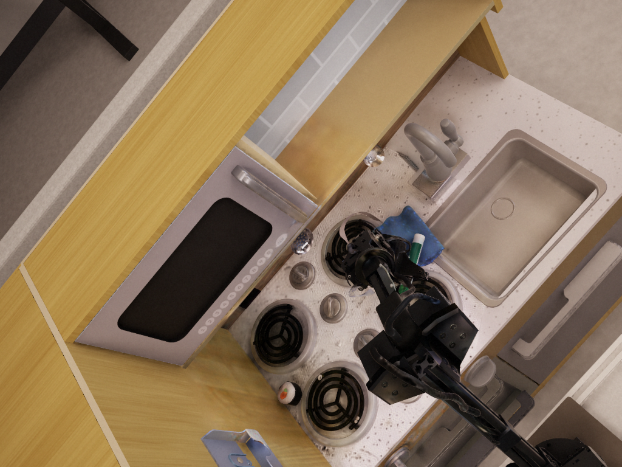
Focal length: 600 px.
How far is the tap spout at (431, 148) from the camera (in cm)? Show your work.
Real span ≈ 9.2 cm
Edge pixels: (407, 124), (450, 167)
Span in pixels = √((450 - 407)² + (167 - 124)²) = 61 px
Depth = focal length × real span / span in pixels = 600 × 9.2 / 61 = 90.5 cm
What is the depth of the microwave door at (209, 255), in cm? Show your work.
Real span ≈ 30.2 cm
Edge pixels: (130, 353), (276, 175)
Span in pixels = √((276 - 130)² + (353 - 175)²) = 230 px
Depth = focal length × real span / span in pixels = 600 × 30.2 / 230 = 78.8 cm
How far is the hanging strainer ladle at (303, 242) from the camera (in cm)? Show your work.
Real span ≈ 4.9 cm
Edge pixels: (294, 253), (312, 233)
Span in pixels = √((312 - 294)² + (253 - 233)²) = 27 px
Depth = focal length × real span / span in pixels = 600 × 4.9 / 27 = 108.9 cm
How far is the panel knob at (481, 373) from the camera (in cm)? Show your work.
Real span ≈ 5.1 cm
Edge pixels: (471, 385), (493, 361)
Span in pixels = √((493 - 471)² + (385 - 361)²) = 33 px
Depth = focal length × real span / span in pixels = 600 × 5.1 / 33 = 92.7 cm
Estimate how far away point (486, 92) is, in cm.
105.3
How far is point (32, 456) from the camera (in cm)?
67.0
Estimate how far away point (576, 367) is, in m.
1.392
